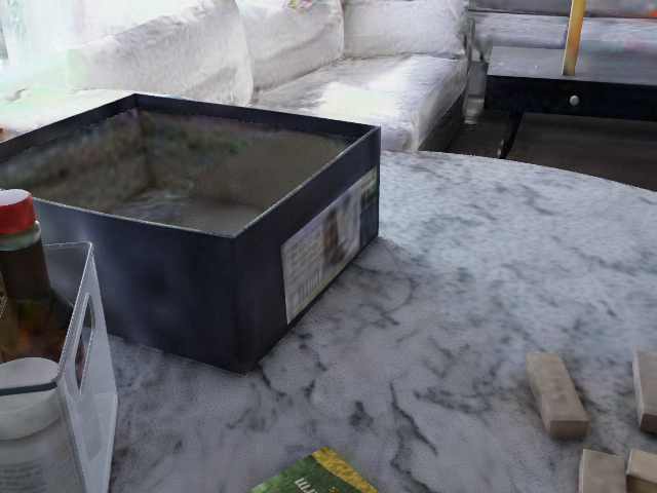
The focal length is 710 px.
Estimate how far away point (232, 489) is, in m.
0.437
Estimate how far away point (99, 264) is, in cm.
54.5
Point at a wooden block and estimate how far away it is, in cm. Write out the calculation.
Location: (559, 416)
Endpoints: (536, 402), (574, 388)
Span in pixels = sqrt((574 - 536)^2 + (402 - 388)^2) = 40 px
Physical span: about 2.8 cm
Distance from the camera = focal length * physical span / span in pixels = 710 * 2.8 / 40 = 49.7 cm
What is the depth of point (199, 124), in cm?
78.5
